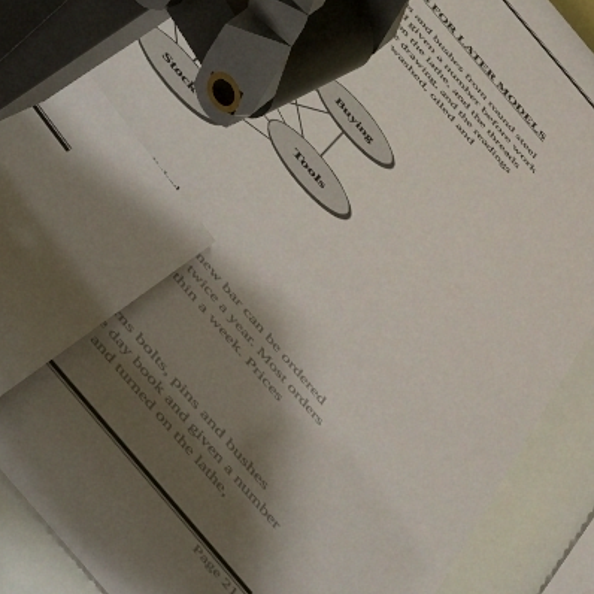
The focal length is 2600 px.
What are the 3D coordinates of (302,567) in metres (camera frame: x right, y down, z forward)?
(0.001, 0.048, 0.458)

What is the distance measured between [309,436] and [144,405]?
4.3 cm

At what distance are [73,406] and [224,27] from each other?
9.9 cm

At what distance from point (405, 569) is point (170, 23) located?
0.12 metres

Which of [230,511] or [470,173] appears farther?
[470,173]

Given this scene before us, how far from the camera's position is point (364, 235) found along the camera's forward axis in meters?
0.54

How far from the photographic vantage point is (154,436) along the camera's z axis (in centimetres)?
44.8

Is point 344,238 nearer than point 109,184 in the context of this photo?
No

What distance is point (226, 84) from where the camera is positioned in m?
0.36

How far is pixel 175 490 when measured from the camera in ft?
1.46

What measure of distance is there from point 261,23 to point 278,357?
0.14 meters

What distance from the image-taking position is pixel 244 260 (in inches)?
19.62

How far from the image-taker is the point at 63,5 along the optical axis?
384mm

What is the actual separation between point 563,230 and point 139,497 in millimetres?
196

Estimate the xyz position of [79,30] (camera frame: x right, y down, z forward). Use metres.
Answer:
(-0.032, -0.039, 0.383)

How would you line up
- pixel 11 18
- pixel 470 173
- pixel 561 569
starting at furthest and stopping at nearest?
1. pixel 470 173
2. pixel 561 569
3. pixel 11 18

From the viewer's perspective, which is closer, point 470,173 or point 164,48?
point 164,48

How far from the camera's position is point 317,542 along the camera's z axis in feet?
1.53

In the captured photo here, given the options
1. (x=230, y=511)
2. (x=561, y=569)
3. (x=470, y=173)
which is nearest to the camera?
(x=230, y=511)

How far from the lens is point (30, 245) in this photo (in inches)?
17.60

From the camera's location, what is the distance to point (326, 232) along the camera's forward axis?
52.6 cm

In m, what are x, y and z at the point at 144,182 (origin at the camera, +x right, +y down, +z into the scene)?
(-0.028, -0.021, 0.484)

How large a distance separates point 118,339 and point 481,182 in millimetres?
154
